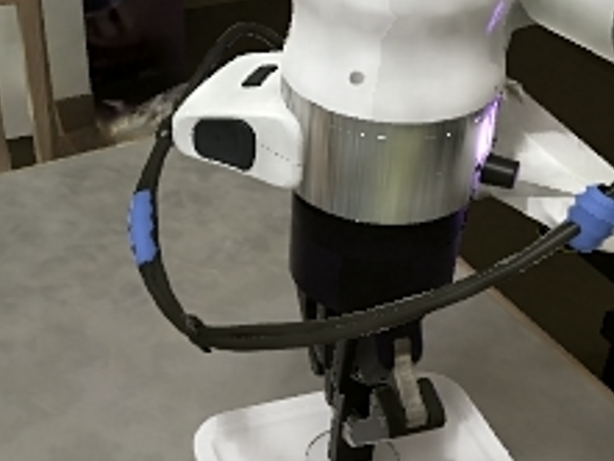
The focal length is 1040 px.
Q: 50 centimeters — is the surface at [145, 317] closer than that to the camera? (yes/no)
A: No
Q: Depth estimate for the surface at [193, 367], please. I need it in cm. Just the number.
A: 84.0
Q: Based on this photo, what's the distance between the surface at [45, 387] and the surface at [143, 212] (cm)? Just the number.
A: 40.3
